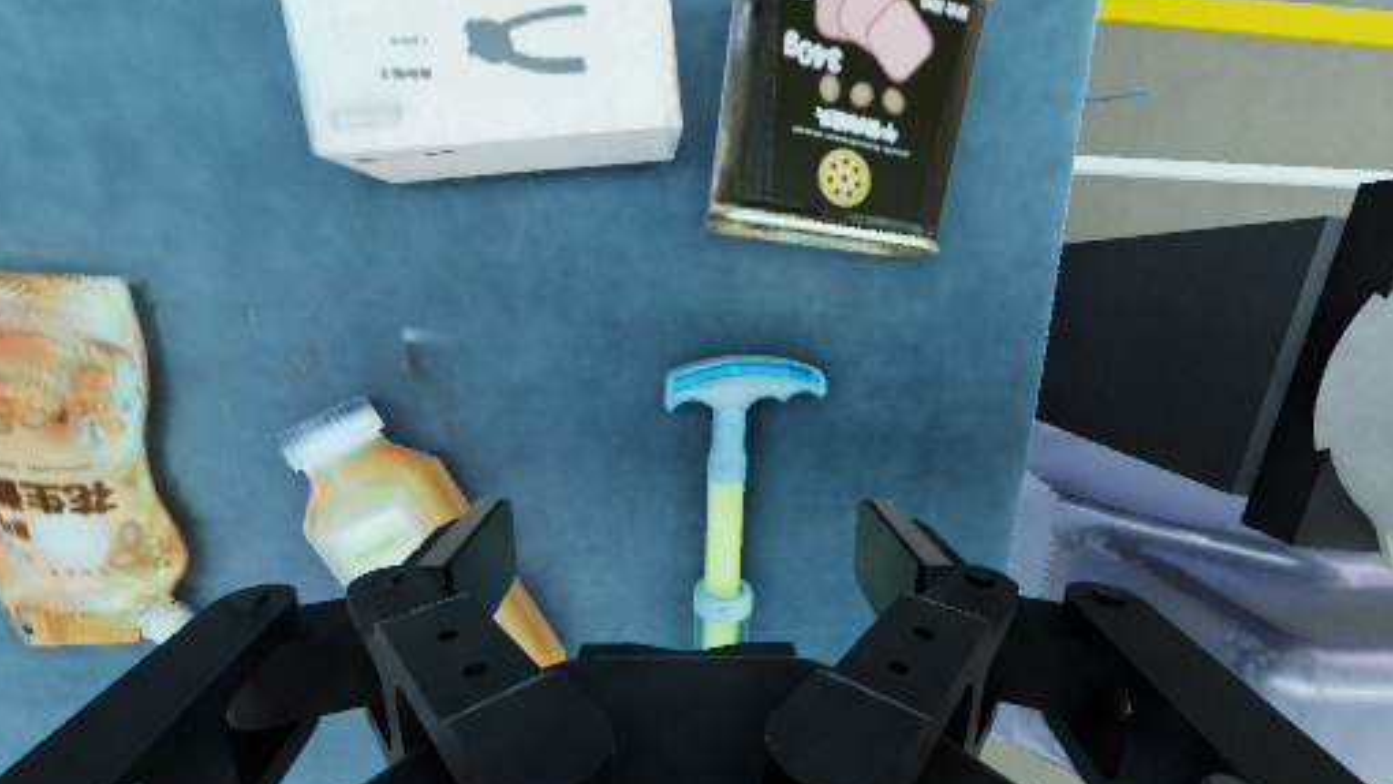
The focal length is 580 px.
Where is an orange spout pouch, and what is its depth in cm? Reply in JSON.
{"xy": [61, 430], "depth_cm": 25.9}
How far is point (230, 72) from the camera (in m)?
0.244
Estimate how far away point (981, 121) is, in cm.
25.6
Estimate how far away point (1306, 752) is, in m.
0.064
